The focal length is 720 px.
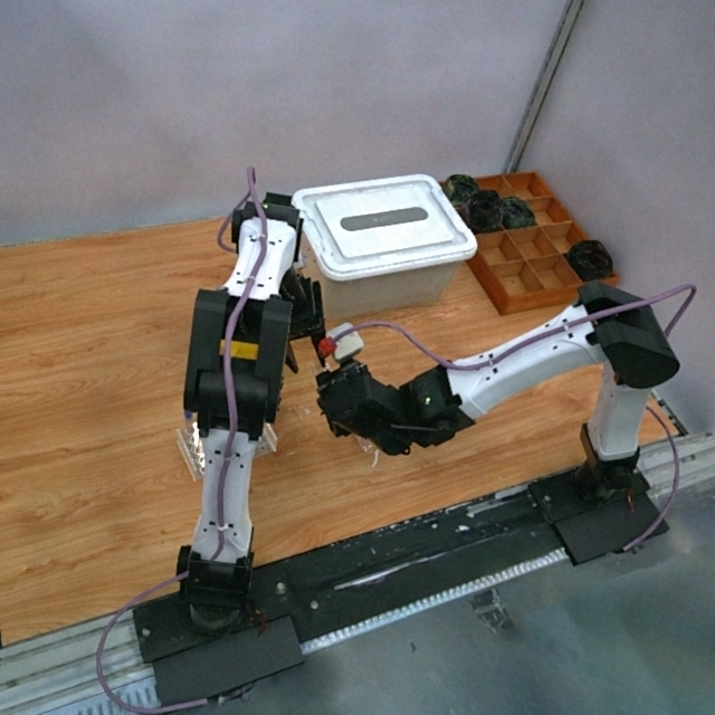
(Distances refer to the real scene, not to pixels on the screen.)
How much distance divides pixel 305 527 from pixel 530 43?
1.039m

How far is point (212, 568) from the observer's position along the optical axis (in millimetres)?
825

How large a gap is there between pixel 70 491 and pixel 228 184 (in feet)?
2.217

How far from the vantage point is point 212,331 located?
2.237 ft

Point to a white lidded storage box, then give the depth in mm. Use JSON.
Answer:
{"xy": [346, 213], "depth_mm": 1255}

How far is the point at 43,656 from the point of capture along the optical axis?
88.6cm

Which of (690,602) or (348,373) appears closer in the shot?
(348,373)

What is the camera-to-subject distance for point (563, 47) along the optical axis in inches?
56.81

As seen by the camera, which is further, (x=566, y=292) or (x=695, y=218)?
(x=566, y=292)

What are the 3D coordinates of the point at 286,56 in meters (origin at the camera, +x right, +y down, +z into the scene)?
(-0.123, -0.522, 1.246)

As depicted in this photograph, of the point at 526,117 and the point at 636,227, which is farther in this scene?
the point at 526,117

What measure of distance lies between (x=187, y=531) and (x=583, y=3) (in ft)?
3.912

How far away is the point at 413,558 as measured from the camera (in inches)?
41.14

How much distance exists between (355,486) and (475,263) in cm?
55.8

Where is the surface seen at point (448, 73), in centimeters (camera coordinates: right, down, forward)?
(17.8, -55.7, 140.8)

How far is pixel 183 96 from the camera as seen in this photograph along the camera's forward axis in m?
1.231

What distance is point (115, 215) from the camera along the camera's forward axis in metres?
1.368

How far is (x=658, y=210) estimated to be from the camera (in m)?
1.318
